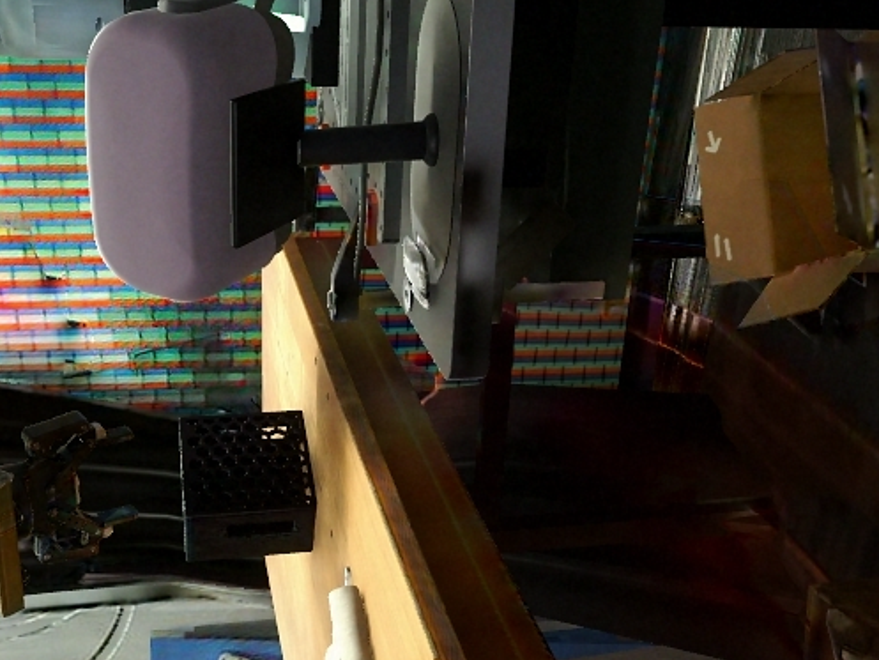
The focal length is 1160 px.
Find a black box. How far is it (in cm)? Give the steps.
Location: (229, 485)
Endpoints: (244, 412), (252, 557)
Size in pixels = √((252 - 244)² + (557 - 412)²) = 145 px
Actual size ≈ 15.6 cm
Distance = focal length × actual size / size in pixels = 1160 × 15.6 / 145 = 124.8 cm
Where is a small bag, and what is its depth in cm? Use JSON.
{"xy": [420, 283], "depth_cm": 74.7}
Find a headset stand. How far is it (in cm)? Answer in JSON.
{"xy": [273, 188], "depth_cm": 66.3}
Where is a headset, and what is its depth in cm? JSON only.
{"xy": [193, 46], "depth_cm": 59.7}
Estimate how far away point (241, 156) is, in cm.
62.6
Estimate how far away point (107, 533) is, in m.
1.184
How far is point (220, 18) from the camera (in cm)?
62.5
